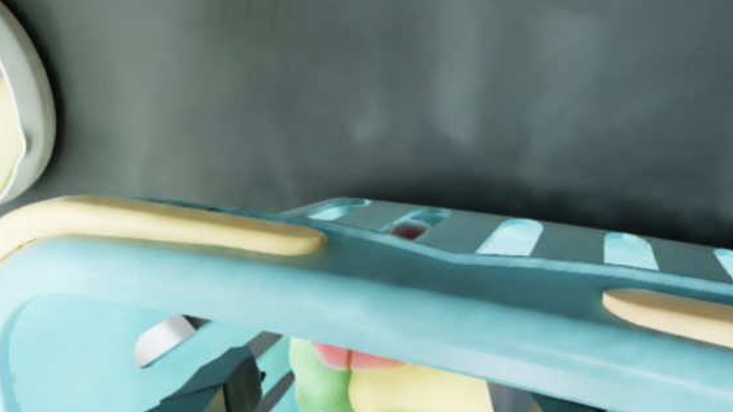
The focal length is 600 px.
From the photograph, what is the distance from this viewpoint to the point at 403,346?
3.68 inches

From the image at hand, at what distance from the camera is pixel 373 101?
22.5 centimetres

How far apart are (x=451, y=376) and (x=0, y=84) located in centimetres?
23.7

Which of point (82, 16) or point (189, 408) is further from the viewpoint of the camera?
point (82, 16)

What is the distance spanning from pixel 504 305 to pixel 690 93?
133 mm

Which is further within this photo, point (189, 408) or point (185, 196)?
point (185, 196)

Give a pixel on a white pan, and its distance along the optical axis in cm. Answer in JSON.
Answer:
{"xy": [38, 115], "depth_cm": 26.6}

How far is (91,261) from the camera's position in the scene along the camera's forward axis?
11.8 cm

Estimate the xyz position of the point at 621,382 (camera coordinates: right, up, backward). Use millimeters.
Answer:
(35, -24, -82)

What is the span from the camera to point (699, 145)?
18.8 cm

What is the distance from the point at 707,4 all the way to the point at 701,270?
0.079 m

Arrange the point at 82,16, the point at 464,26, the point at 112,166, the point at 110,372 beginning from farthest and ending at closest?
the point at 112,166
the point at 82,16
the point at 464,26
the point at 110,372

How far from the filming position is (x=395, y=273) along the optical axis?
10.0 centimetres

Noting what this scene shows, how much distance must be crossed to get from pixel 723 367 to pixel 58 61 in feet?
0.952

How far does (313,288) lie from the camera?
99 mm

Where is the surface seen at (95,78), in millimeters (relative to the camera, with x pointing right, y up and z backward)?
(-124, 58, -273)

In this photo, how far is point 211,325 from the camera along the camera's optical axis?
0.215m

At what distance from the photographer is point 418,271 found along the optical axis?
10.0cm
